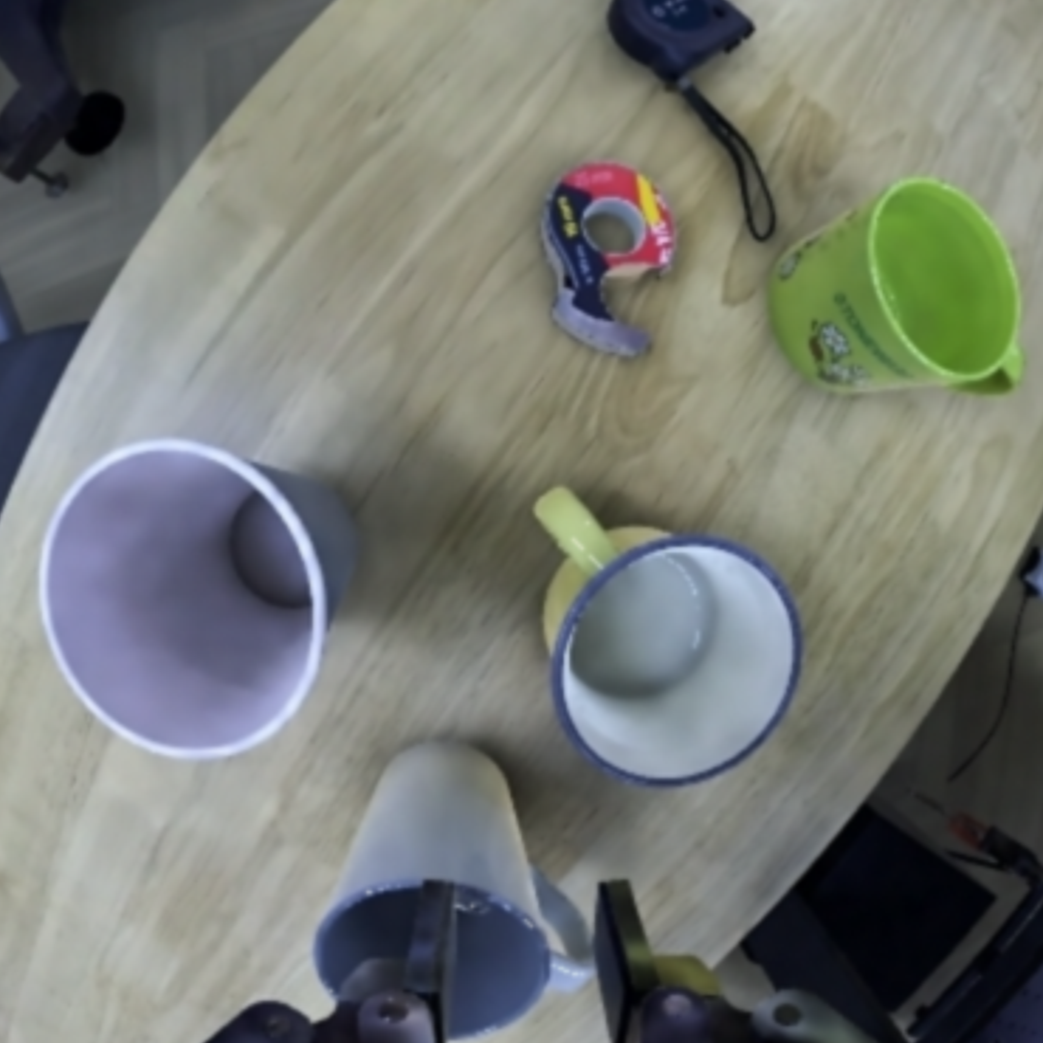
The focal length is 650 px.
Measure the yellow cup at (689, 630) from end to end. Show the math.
Physical size ≈ 9.9 cm
Edges: (546, 643), (800, 621)
Size in pixels = √((800 − 546)² + (643 − 621)²) = 255 px
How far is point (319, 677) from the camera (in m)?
0.308
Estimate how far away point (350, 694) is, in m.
0.310
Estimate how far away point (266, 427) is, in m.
0.287
